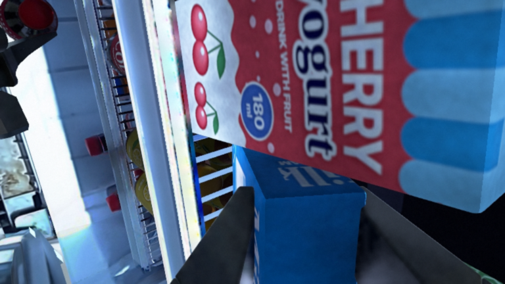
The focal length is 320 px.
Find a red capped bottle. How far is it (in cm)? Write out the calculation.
Location: (96, 146)
Endpoints: (93, 136), (99, 154)
Size in the image = sqrt((99 - 93)^2 + (154 - 136)^2) = 19 px
True size: about 3.0 cm
Depth = focal length * true size / size in the image = 320 * 3.0 / 19 = 50.5 cm
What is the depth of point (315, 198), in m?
0.071
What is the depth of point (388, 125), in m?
0.061
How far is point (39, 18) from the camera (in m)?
0.300
